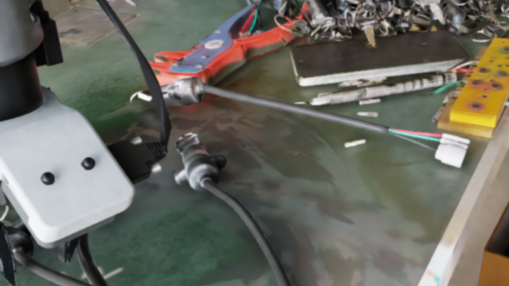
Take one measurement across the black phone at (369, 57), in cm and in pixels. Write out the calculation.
Real span: about 17.3 cm
Edges: (293, 66), (463, 47)
Span in the image = sqrt((463 - 293)^2 + (66 - 47)^2) = 171 px
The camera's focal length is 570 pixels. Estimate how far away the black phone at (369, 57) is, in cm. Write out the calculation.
Distance from the camera = focal length * real span / span in the image = 570 * 17.3 / 171 = 57.7 cm
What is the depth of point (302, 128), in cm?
50.4
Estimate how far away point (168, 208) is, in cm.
43.2
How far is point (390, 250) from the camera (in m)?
0.378
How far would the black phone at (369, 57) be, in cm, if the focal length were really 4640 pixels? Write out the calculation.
Distance from the camera = focal length * real span / span in the image = 4640 * 17.3 / 171 = 469.4 cm
